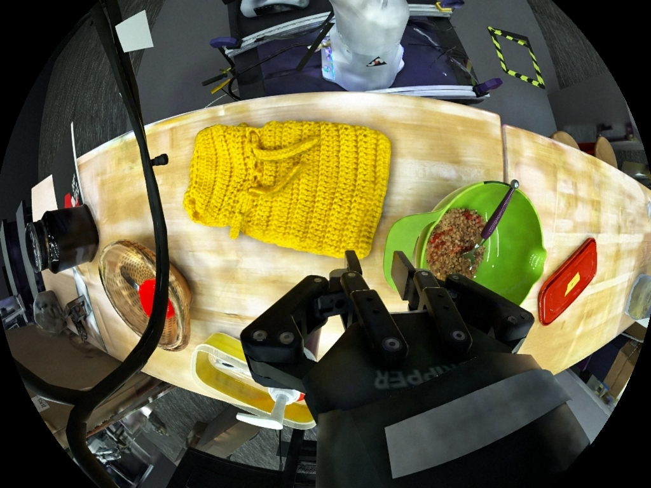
[INFO] the black jar at <70, 228> / the loose lentils at <444, 230> distance (cm): 69.7
[INFO] camera depth of the red flat lid at <548, 305> (cm): 29.3
[INFO] the black jar at <70, 228> vs the point at <524, 286> closest: point at <524, 286>
